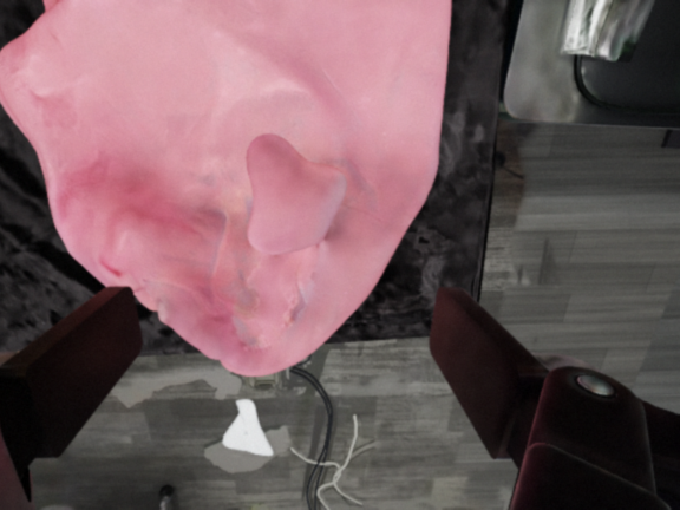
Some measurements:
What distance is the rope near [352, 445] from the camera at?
About 1508 mm
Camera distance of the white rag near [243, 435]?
About 1415 mm
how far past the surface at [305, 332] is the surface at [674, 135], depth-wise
About 936 mm
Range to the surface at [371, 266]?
About 187 mm
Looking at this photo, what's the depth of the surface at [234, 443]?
About 1439 mm
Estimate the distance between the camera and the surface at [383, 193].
About 185 mm
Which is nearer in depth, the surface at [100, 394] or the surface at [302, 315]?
The surface at [100, 394]
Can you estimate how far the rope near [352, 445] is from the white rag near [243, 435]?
About 490 mm
